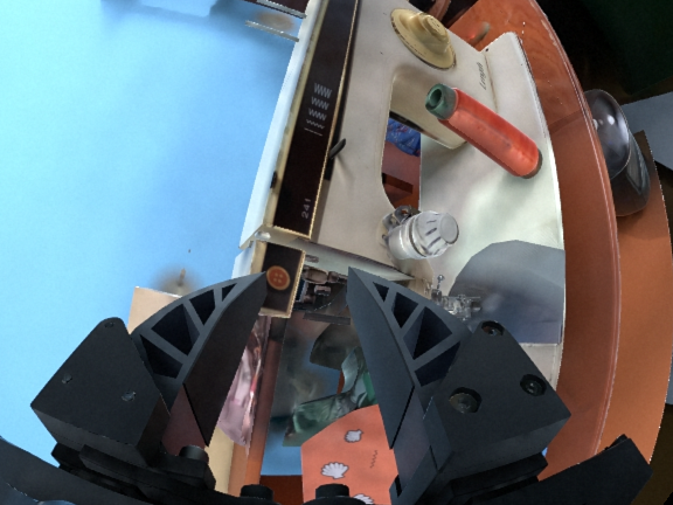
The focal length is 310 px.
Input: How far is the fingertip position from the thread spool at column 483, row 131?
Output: 15.8 centimetres
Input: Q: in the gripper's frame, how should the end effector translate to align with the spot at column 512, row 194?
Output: 18.1 centimetres right, then 1.5 centimetres up
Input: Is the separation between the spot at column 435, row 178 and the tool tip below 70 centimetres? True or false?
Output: true
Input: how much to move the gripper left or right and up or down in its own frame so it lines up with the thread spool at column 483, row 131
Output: 11.8 centimetres right, then 6.5 centimetres up
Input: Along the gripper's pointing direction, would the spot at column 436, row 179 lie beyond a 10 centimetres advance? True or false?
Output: true
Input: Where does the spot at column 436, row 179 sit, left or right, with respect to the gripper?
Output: right
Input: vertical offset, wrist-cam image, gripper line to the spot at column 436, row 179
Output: 0.5 centimetres up
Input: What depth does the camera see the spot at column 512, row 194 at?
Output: 22.9 centimetres
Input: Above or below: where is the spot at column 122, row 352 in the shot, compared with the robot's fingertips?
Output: below
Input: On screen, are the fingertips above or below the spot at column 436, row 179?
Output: below
